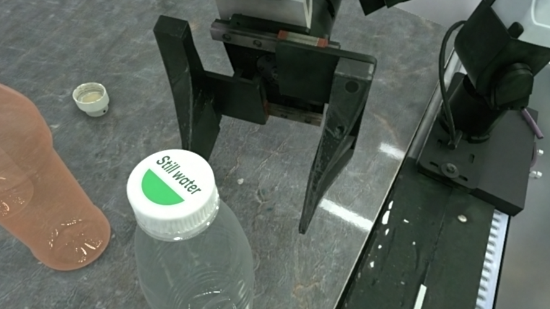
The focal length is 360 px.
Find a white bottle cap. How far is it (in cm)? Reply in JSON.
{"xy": [168, 197], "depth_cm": 12.8}
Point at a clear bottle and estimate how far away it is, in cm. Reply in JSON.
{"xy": [197, 289], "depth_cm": 16.2}
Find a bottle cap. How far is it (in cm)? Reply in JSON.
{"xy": [93, 101], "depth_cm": 42.1}
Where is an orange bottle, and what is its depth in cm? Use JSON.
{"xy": [20, 173], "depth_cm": 21.0}
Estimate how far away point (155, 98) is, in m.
0.46
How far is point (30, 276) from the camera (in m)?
0.32
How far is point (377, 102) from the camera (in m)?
0.50
